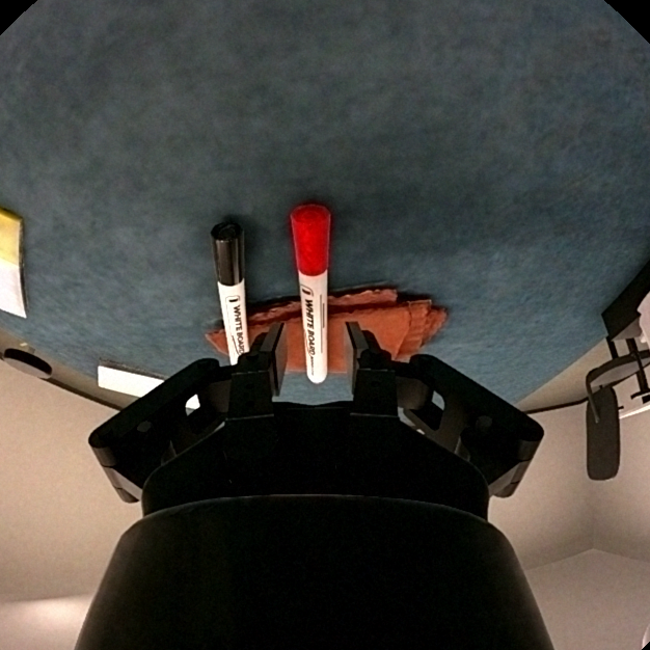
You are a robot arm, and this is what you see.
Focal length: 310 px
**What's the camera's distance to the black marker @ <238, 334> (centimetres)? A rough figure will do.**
19 cm.

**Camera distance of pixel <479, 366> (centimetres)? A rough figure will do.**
32 cm.

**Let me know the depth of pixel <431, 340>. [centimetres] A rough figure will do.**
26 cm.

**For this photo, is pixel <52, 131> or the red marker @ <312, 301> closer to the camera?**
Pixel <52, 131>.

